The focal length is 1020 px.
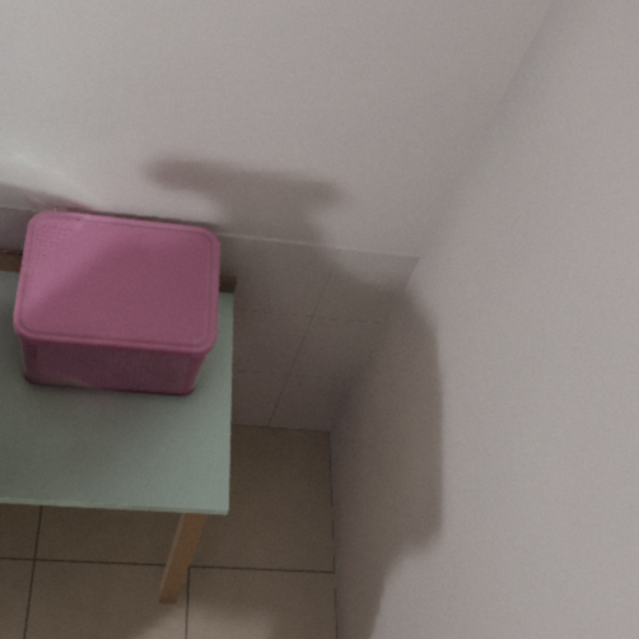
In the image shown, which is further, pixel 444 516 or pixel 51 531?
pixel 51 531

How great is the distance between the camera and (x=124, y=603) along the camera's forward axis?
266.0cm

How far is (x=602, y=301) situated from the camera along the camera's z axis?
1.428 m

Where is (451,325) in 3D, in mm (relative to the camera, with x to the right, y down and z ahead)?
(266, 11, 2053)

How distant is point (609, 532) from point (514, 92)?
83.4 centimetres

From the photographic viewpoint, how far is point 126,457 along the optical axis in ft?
6.822

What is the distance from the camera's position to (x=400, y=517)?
227.8 cm

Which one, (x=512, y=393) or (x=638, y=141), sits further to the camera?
(x=512, y=393)

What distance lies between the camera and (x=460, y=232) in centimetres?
204.9

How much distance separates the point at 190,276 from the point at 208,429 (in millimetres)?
330

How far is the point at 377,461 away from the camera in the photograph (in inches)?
98.57

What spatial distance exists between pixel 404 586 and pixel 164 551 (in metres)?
0.810

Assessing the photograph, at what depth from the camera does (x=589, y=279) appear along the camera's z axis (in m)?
1.471

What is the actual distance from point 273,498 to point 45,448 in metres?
0.980

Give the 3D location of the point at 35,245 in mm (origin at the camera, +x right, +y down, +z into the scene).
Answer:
(-568, -149, 2030)

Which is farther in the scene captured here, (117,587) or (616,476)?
(117,587)

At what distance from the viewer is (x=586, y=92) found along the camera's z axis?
1.534m
